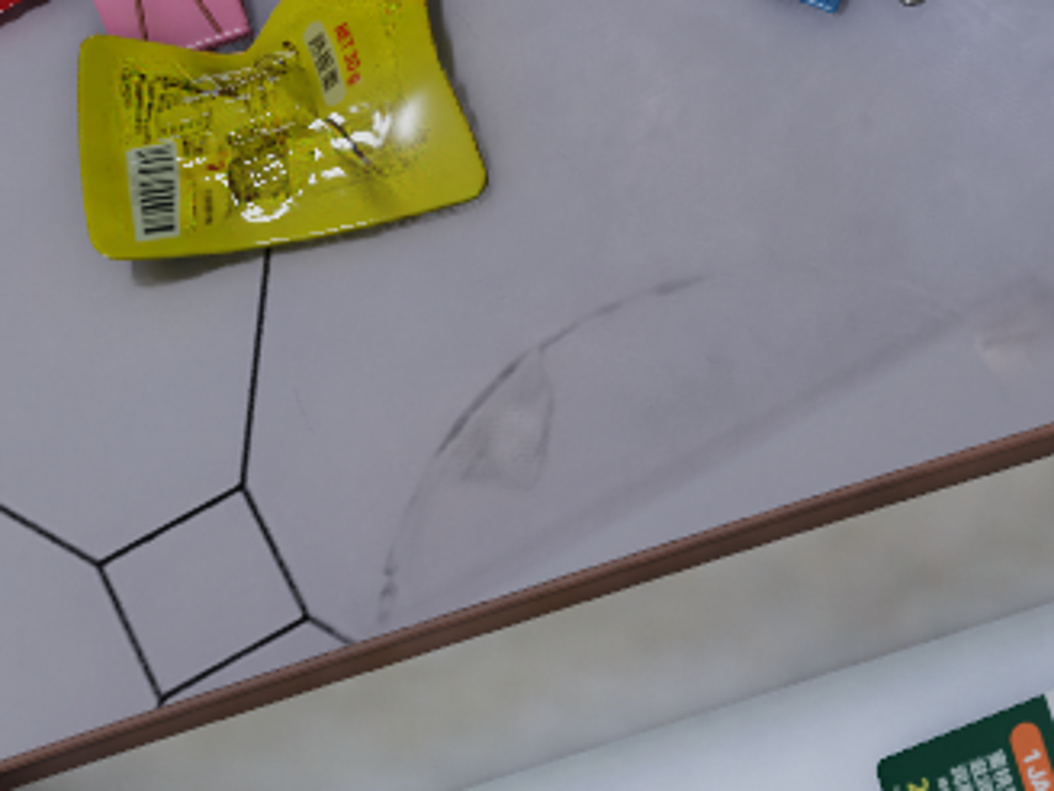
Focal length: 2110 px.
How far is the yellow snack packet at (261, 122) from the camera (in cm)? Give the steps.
Actual size ≈ 10.7 cm
Edges: (80, 168), (445, 76)
Size in the image = √((445 − 80)² + (168 − 76)²) = 376 px
Distance from the camera = focal length × actual size ÷ size in the image = 2110 × 10.7 ÷ 376 = 60.0 cm
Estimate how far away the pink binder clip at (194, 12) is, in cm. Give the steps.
Actual size ≈ 4.2 cm
Edges: (100, 12), (247, 12)
Size in the image = 247 − 100 = 147 px
Distance from the camera = focal length × actual size ÷ size in the image = 2110 × 4.2 ÷ 147 = 60.3 cm
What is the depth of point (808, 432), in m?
0.574
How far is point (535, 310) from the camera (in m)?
0.595
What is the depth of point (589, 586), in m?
0.439
